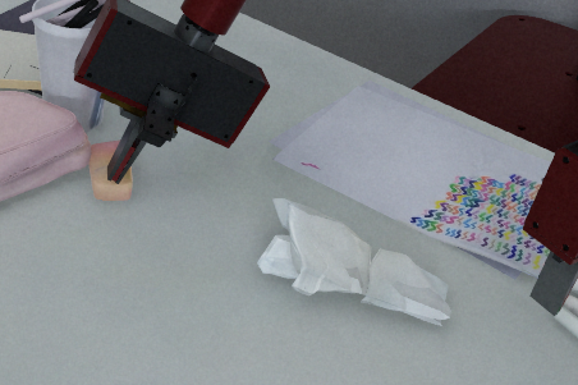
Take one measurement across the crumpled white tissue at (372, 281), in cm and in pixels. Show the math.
Physical size ~ 15.9 cm
Endpoints: (274, 235), (449, 318)
Apparent size = sqrt((449 - 274)**2 + (318 - 235)**2) = 194 px
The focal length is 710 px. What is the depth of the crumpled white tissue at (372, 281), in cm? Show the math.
Distance from the camera = focal length * physical size / apparent size = 710 * 15.9 / 194 = 58.2 cm
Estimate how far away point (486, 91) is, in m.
1.127
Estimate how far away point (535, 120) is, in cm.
106.7
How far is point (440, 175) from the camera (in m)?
0.776
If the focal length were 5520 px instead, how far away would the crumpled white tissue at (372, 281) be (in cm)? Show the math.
Distance from the camera = focal length * physical size / apparent size = 5520 * 15.9 / 194 = 452.4 cm
